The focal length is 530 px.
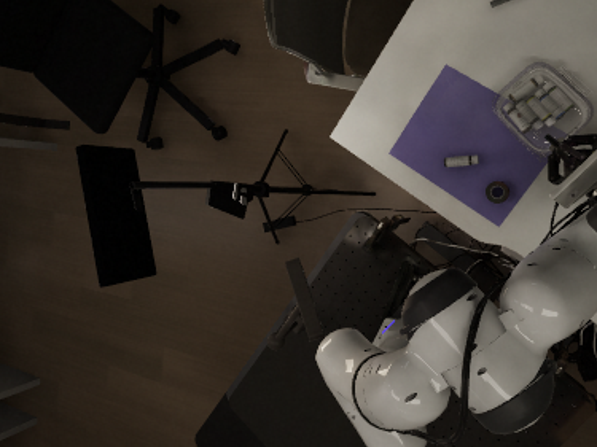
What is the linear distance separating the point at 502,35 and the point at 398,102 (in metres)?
0.284

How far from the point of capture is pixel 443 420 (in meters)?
1.312

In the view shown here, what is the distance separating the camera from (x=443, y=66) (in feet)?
4.219

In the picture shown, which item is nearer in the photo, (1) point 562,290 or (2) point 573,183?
(1) point 562,290

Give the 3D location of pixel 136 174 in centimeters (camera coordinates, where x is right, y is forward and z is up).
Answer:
(-44.6, 146.7, 13.6)

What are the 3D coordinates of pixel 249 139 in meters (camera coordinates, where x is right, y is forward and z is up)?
(-0.222, 2.386, 0.380)

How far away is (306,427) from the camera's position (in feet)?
4.866

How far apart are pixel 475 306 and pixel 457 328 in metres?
0.037

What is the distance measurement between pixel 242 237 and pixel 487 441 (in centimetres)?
142.8

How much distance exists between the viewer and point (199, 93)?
8.155 feet

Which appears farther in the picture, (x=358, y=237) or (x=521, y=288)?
(x=358, y=237)

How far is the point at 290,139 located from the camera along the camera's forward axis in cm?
229.7

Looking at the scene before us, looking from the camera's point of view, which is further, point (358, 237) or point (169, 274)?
point (169, 274)

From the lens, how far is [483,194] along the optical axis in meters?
1.266

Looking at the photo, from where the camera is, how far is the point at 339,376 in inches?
36.08

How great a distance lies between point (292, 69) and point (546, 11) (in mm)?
1257

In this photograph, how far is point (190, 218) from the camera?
255.4 cm

